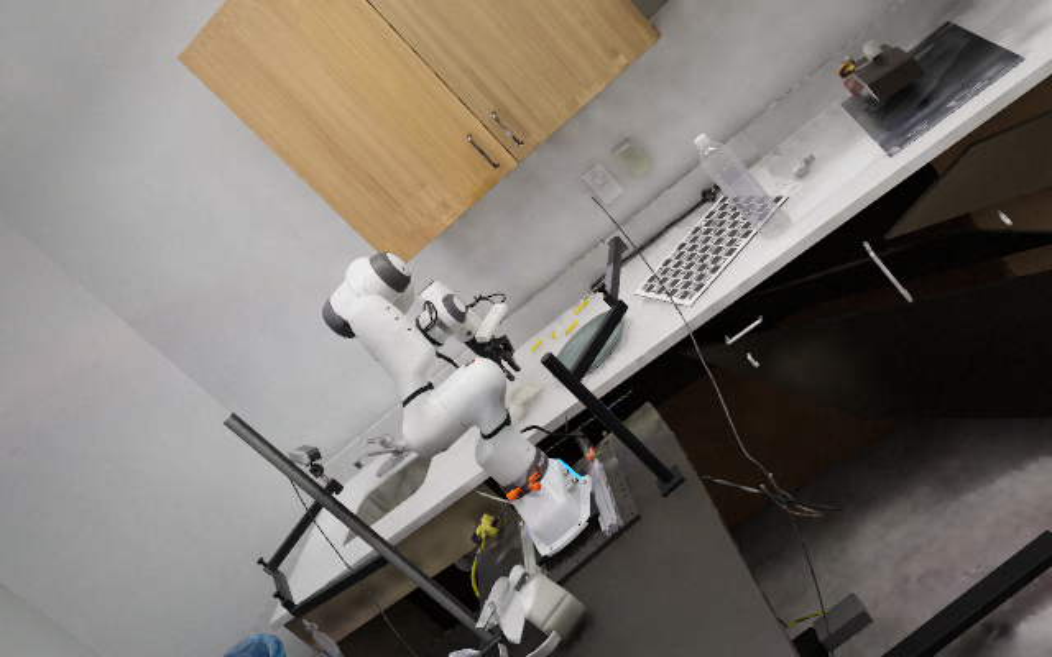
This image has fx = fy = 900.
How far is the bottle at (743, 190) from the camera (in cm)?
210.5
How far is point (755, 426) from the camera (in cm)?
273.9
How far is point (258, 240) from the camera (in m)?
2.84
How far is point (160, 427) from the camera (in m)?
3.05
